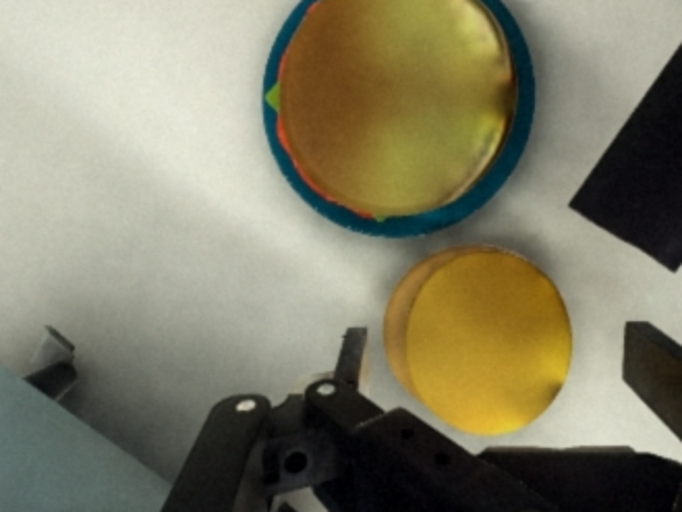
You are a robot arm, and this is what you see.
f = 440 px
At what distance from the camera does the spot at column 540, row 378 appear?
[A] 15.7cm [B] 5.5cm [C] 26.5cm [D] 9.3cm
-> A
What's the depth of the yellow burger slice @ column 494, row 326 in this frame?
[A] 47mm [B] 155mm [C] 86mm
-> B
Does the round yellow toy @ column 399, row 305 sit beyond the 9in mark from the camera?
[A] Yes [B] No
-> B
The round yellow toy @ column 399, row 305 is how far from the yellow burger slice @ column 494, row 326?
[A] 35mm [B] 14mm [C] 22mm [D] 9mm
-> A
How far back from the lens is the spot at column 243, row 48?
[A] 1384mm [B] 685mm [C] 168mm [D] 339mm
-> C
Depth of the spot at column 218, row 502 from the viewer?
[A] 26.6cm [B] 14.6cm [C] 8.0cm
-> C
